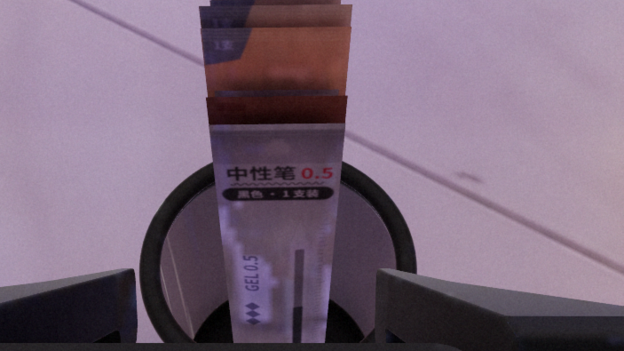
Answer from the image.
1. What's the depth to the white pen packet at pixel column 261, row 243 (inches)?
8.1
2. In the left-right direction, how far is the surface at column 297, row 227 from the fingers (inches)? Use signs: + is left.
-0.4
3. From the tips of the fingers, how far forward along the approach axis is the surface at column 351, row 183 (inches)?
4.7
4. Is the fingertip distance to the surface at column 280, row 58 shorter than 3.8 inches?
Yes.
5. How far forward of the tool tip is the surface at column 297, row 227, along the tool axis (inches)?
2.1
